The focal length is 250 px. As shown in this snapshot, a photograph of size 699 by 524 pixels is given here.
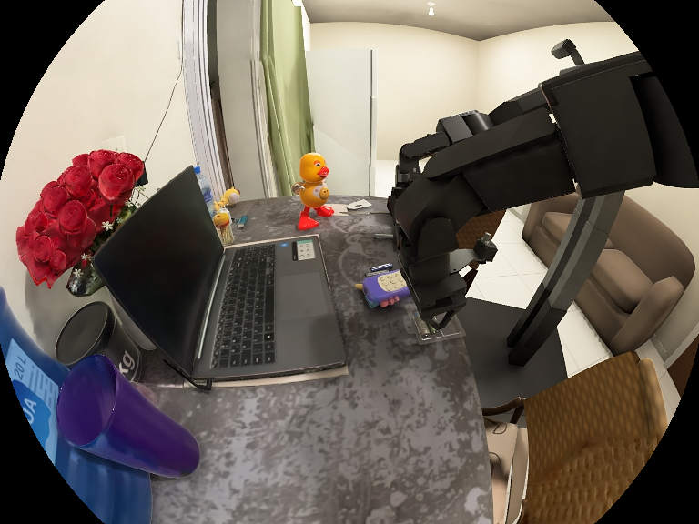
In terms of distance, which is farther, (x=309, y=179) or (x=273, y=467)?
(x=309, y=179)

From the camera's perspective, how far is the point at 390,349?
362 mm

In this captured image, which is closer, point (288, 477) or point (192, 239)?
point (288, 477)

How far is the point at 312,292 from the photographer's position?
0.445m

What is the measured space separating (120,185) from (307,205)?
0.490 metres

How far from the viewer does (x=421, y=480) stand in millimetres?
201

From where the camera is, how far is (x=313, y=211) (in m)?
0.755

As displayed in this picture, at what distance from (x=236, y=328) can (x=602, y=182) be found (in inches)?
19.51

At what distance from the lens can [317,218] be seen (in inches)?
28.10

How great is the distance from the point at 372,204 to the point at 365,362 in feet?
1.858

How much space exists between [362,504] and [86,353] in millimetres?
402

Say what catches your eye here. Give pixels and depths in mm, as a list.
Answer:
- purple toy phone (386, 289): 440 mm
- red rose bouquet (91, 195): 180 mm
- grey laptop (266, 325): 382 mm
- purple cup (137, 428): 123 mm

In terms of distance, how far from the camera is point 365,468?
0.219 metres

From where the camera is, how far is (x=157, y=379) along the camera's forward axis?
289 mm

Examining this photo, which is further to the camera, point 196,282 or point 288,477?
point 196,282

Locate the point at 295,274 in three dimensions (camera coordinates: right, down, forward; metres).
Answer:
(-0.108, 0.025, 0.487)

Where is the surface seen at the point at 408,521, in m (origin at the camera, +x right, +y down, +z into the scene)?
(0.065, 0.288, 0.159)

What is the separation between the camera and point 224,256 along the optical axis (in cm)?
53.5
